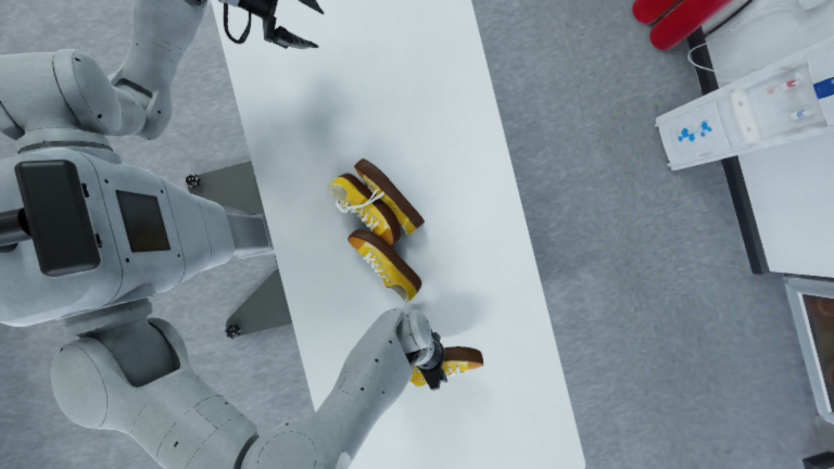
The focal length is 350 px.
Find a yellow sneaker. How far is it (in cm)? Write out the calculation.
Pixel: (376, 249)
Edge pixels: (355, 230), (414, 295)
Size in the image = sqrt((414 - 355)**2 + (295 - 230)**2) = 88 px
Real size ~ 23.0 cm
Distance = focal length * real size / size in the image = 350 * 23.0 / 88 = 91.5 cm
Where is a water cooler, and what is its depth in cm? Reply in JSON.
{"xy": [808, 76], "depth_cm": 118.3}
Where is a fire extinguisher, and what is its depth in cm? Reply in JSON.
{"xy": [691, 14], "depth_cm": 156.3}
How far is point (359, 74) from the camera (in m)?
0.98
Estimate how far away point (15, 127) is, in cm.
46.0
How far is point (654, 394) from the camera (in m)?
1.80
